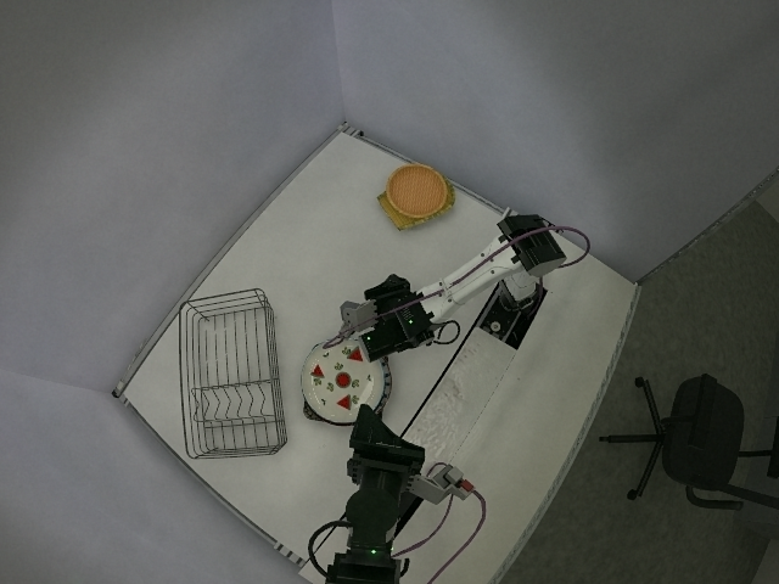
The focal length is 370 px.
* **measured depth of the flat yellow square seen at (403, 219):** 1.049 meters
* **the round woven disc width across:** 0.180 meters
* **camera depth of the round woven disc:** 1.071 meters
